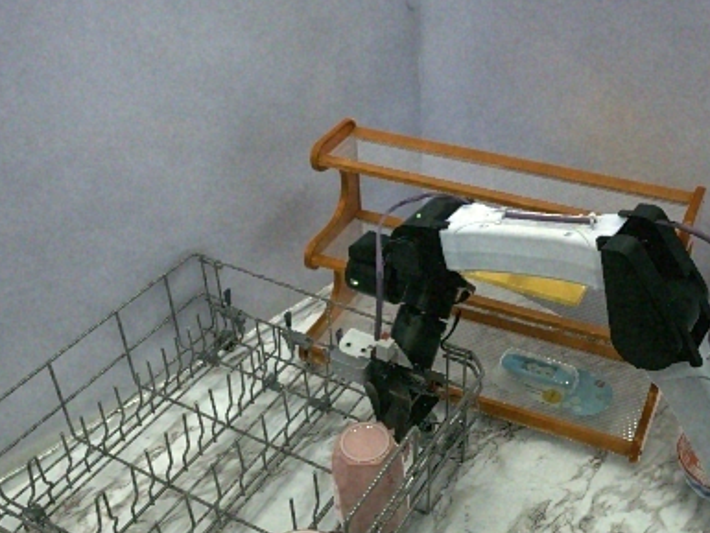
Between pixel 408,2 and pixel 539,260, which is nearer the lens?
Should be pixel 539,260.
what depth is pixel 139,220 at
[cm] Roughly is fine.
Maybe 114 centimeters.
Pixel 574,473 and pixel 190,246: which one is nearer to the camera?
Pixel 574,473 sits closer.
